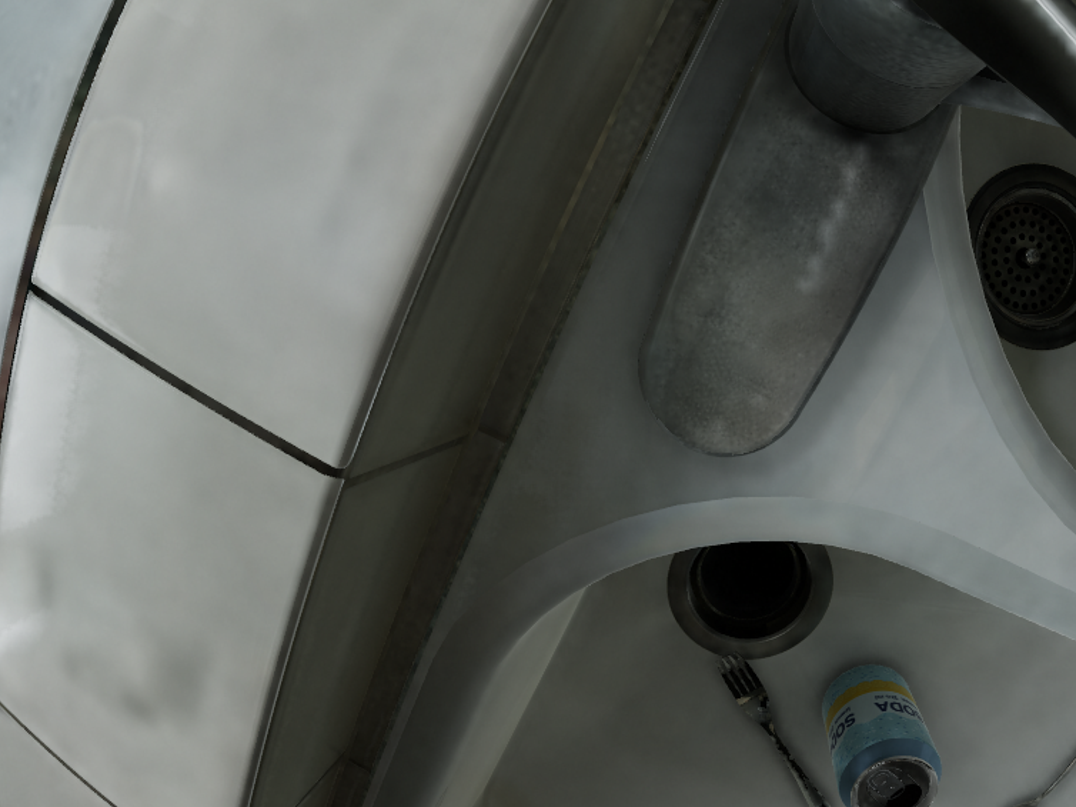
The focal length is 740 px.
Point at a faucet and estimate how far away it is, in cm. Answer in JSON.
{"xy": [802, 154], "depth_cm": 19.9}
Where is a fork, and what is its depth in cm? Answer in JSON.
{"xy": [752, 702], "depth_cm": 49.6}
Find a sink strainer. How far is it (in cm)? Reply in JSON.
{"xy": [1043, 262], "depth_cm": 42.4}
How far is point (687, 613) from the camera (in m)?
0.499
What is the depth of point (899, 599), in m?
0.482
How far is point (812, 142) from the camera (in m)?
0.198
